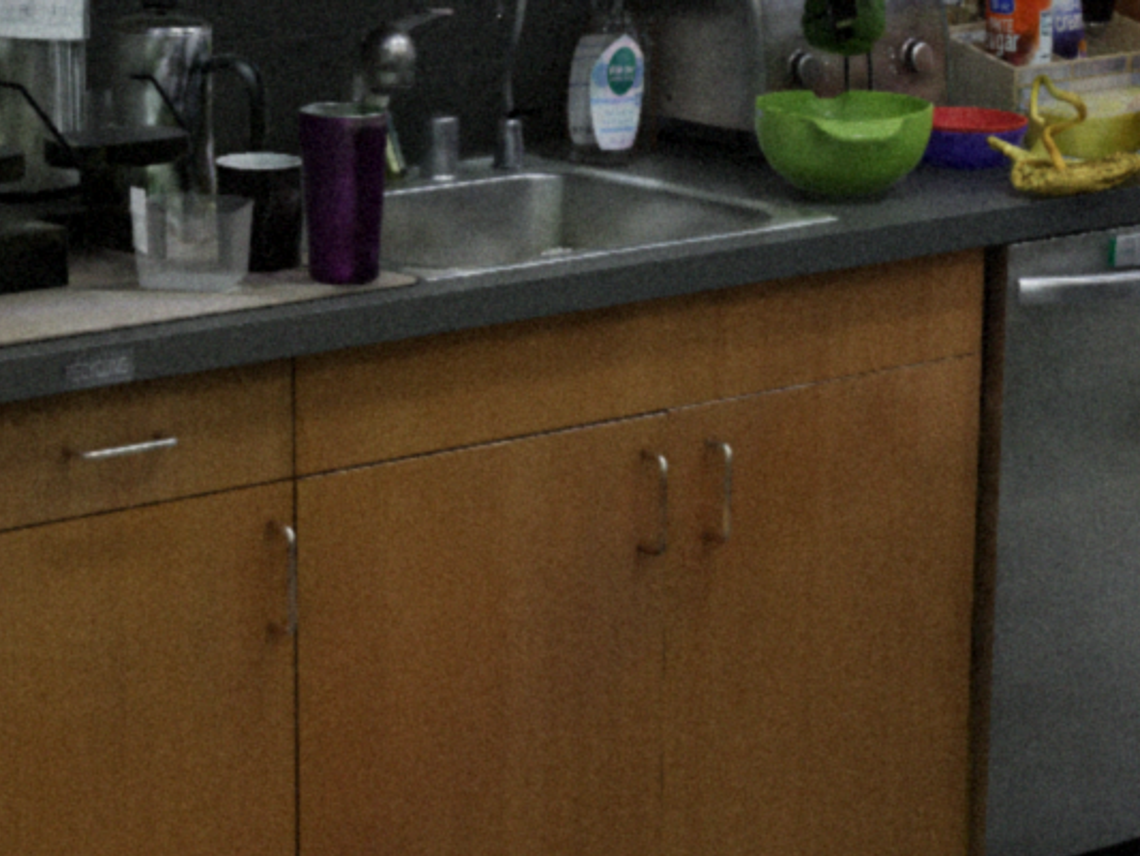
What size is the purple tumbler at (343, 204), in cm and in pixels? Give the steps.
Actual size ~ 17.4 cm
Edge pixels: (343, 102), (343, 284)
Size in the image = 284 - 102 = 182 px
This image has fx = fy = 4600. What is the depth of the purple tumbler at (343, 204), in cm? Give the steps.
Depth = focal length * actual size / size in the image = 4600 * 17.4 / 182 = 439.8 cm
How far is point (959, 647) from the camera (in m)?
4.895
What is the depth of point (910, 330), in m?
4.731
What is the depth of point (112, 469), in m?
4.070
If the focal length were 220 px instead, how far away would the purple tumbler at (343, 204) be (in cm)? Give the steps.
Depth = focal length * actual size / size in the image = 220 * 17.4 / 182 = 21.0 cm
